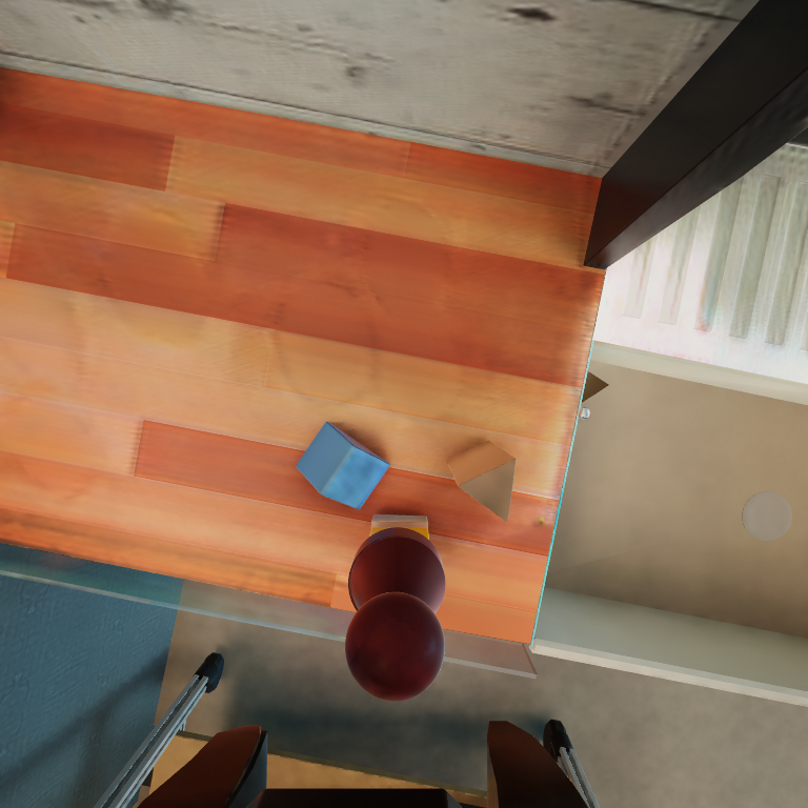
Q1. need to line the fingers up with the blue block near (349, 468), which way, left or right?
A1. left

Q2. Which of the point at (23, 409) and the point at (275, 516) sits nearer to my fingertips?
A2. the point at (275, 516)

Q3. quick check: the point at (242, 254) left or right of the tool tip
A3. left

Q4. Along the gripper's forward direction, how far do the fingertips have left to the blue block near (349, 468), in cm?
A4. 13.5 cm

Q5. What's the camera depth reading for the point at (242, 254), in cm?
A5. 28.5 cm

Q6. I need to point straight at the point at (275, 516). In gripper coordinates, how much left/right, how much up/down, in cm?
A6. 6.1 cm left; 2.9 cm up

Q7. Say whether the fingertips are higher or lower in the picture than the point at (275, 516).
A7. lower

